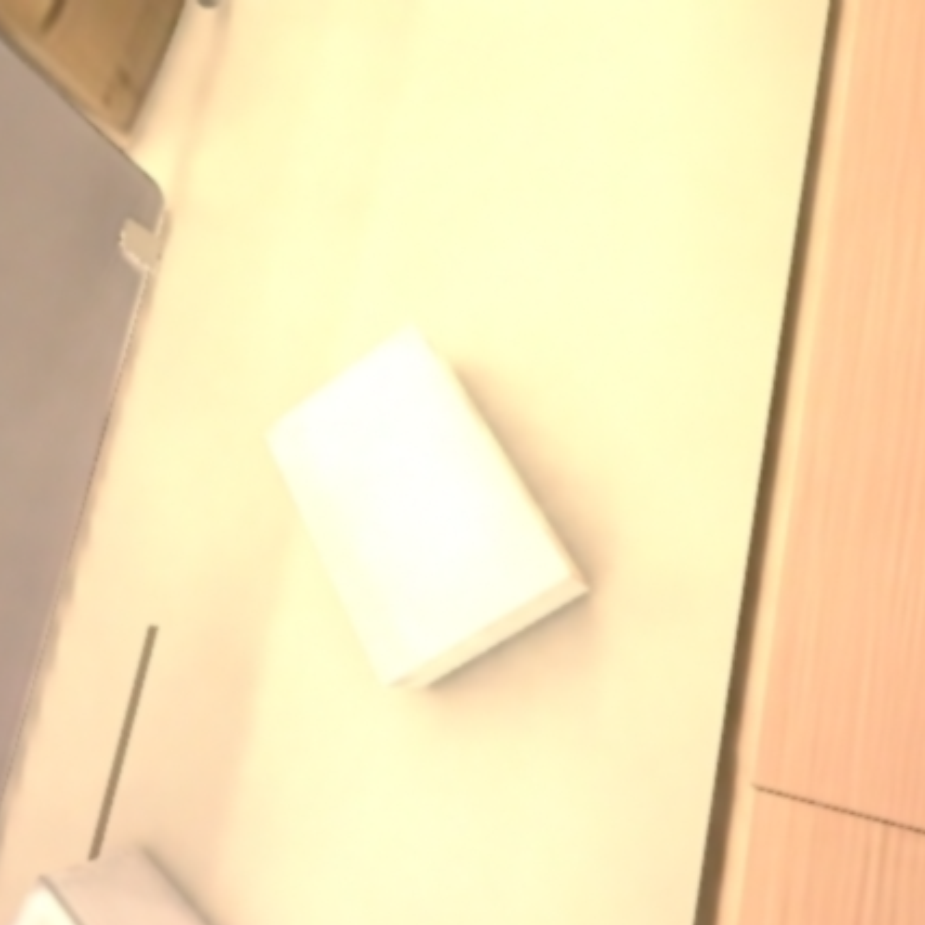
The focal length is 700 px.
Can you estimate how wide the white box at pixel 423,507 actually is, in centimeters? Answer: 16.4 centimeters
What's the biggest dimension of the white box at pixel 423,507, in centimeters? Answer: 25.3 centimeters
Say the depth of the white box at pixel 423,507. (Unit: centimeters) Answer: 53.2 centimeters
